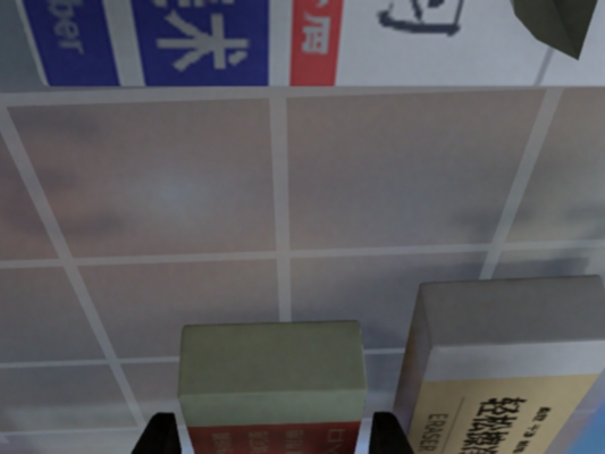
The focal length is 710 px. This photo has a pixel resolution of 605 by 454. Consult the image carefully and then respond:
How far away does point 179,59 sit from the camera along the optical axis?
54mm

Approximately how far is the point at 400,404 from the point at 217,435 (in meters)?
0.03

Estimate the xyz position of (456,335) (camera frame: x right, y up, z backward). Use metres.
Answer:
(0.020, -0.014, -0.094)

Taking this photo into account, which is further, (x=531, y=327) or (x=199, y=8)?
(x=531, y=327)

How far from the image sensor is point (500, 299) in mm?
97

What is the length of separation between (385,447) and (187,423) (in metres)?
0.03

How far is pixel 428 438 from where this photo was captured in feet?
0.39

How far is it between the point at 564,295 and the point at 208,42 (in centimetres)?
6.6

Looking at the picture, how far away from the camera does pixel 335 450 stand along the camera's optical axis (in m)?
0.12

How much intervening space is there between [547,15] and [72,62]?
4.4cm

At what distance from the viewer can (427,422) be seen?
113 millimetres

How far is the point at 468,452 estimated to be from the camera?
12.4cm

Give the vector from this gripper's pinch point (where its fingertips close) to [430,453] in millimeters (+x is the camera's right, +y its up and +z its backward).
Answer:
(27, -5, -4)

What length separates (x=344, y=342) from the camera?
0.342 ft

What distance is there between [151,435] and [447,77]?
0.248ft

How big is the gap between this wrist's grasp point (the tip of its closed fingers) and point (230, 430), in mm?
13

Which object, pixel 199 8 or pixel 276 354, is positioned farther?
pixel 276 354

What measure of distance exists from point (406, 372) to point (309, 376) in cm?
2.0

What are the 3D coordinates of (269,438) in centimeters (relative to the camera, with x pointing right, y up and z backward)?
(-0.5, -3.4, -11.2)

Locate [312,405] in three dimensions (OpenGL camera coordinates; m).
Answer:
(0.001, -0.026, -0.102)

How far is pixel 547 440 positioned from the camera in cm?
12.1

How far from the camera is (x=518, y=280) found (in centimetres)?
9.9
